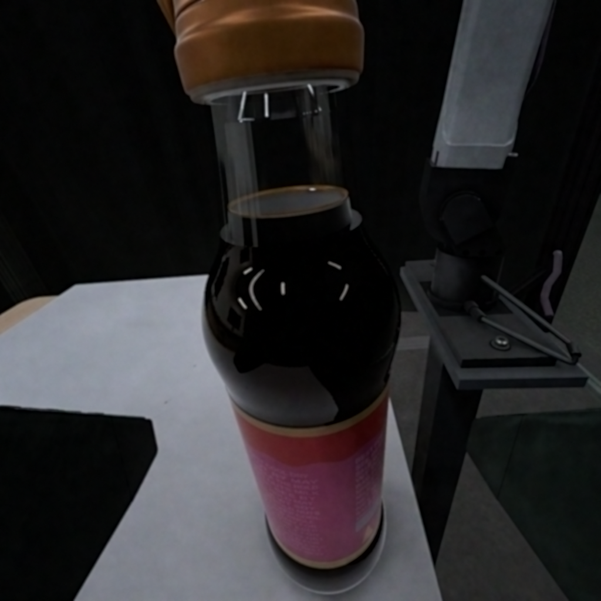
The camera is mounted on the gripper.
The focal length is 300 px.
Q: which one is more distant the soy sauce bottle at (317,458) or pixel (187,63)
Reply in plain English.
A: Of the pair the soy sauce bottle at (317,458) and pixel (187,63), the one farther out is the soy sauce bottle at (317,458).
Q: Give me the direct distance from the soy sauce bottle at (317,458) to pixel (367,296). Reply in plain English.
A: The straight-line distance between the soy sauce bottle at (317,458) and pixel (367,296) is 5.5 cm.
Q: What's the depth of pixel (185,413) in this frame? Reply in plain English.
A: By my estimate, pixel (185,413) is 26.2 cm from the camera.
Q: Camera-wise, pixel (367,296) or pixel (415,543), which is closer? Reply in plain English.
A: Weighing pixel (367,296) against pixel (415,543) for camera distance, the nearer is pixel (367,296).
Q: depth check: pixel (417,528) vs pixel (572,354), which is farther
Reply in plain English.
A: Ranking pixel (417,528) and pixel (572,354) by depth, the farther comes out as pixel (572,354).
